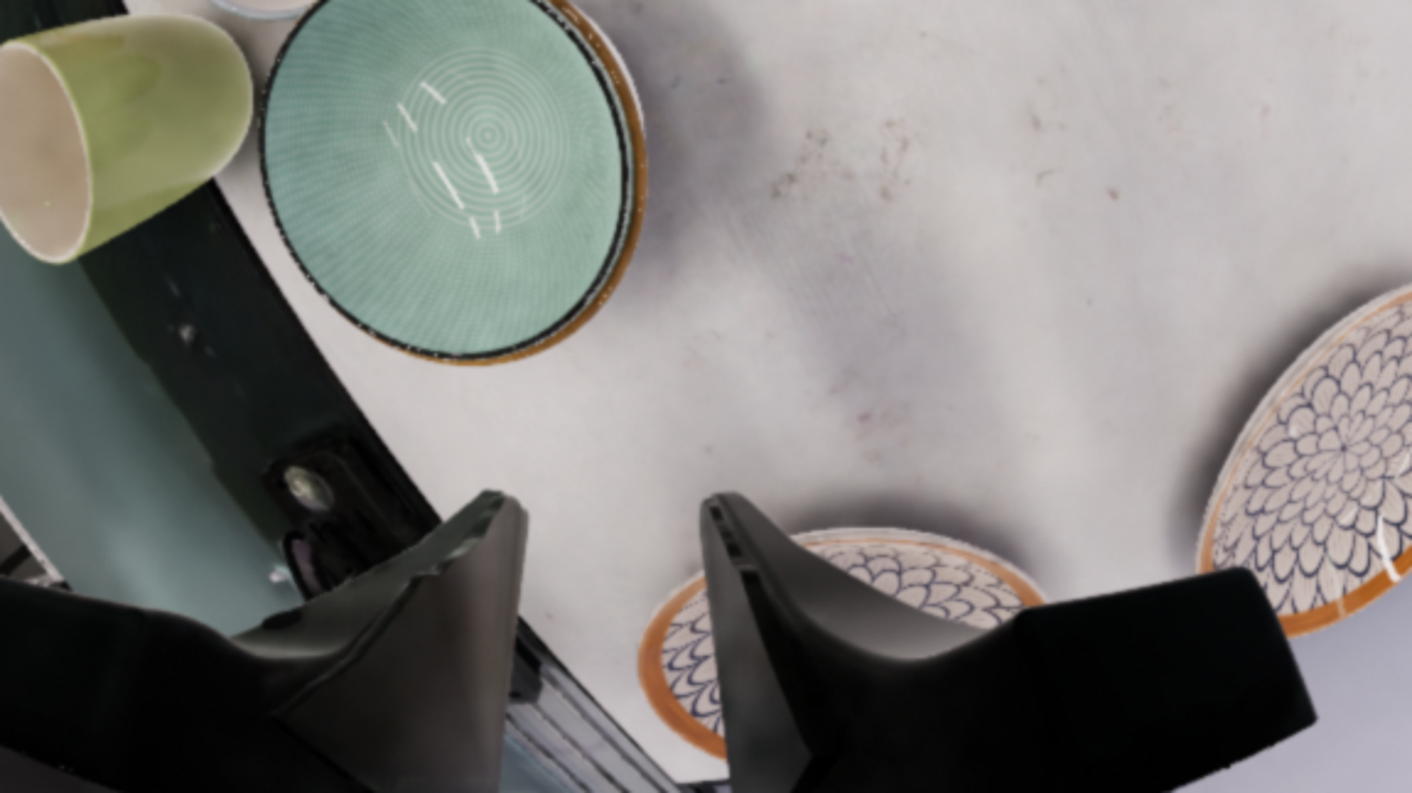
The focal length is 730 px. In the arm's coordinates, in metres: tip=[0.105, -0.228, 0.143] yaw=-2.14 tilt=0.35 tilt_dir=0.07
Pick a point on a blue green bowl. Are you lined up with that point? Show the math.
Blue green bowl: at (494, 123)
Spot straight below the gripper: (700, 241)
Gap right in the picture ≈ -0.063 m
Gap up in the picture ≈ 0.047 m
Picture right, in the arm's axes = (cos(yaw), sin(yaw)) = (cos(-2.14), sin(-2.14)) = (-0.539, -0.842)
Picture up, in the arm's axes = (-sin(yaw), cos(yaw)) = (0.842, -0.539)
Move = gap right × picture right + gap up × picture up = -0.063 × (-0.539, -0.842) + 0.047 × (0.842, -0.539) = (0.074, 0.028) m
Goal = tip + move = (0.105, -0.228) + (0.074, 0.028) = (0.179, -0.200) m
Length of the move = √(0.074² + 0.028²) = 0.079 m
Lined up (within 0.02 m)? 0.079 ≥ 0.02, so no
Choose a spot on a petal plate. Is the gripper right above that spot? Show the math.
Petal plate: at (1349, 516)
Spot straight below the gripper: (700, 241)
Gap right in the picture ≈ 0.358 m
Gap up in the picture ≈ -0.110 m
Picture right, in the arm's axes = (cos(yaw), sin(yaw)) = (cos(-2.14), sin(-2.14)) = (-0.539, -0.842)
Picture up, in the arm's axes = (-sin(yaw), cos(yaw)) = (0.842, -0.539)
Move = gap right × picture right + gap up × picture up = 0.358 × (-0.539, -0.842) + (-0.110) × (0.842, -0.539) = (-0.286, -0.242) m
Goal = tip + move = (0.105, -0.228) + (-0.286, -0.242) = (-0.181, -0.470) m
Length of the move = √((-0.286)² + (-0.242)²) = 0.375 m
Lined up (within 0.02 m)? 0.375 ≥ 0.02, so no
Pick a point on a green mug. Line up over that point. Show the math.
Green mug: at (136, 138)
Spot straight below the gripper: (700, 241)
Gap right in the picture ≈ -0.177 m
Gap up in the picture ≈ 0.058 m
Picture right, in the arm's axes = (cos(yaw), sin(yaw)) = (cos(-2.14), sin(-2.14)) = (-0.539, -0.842)
Picture up, in the arm's axes = (-sin(yaw), cos(yaw)) = (0.842, -0.539)
Move = gap right × picture right + gap up × picture up = -0.177 × (-0.539, -0.842) + 0.058 × (0.842, -0.539) = (0.144, 0.118) m
Goal = tip + move = (0.105, -0.228) + (0.144, 0.118) = (0.249, -0.110) m
Length of the move = √(0.144² + 0.118²) = 0.186 m
Lined up before moving (within 0.02 m)? 0.186 ≥ 0.02, so no
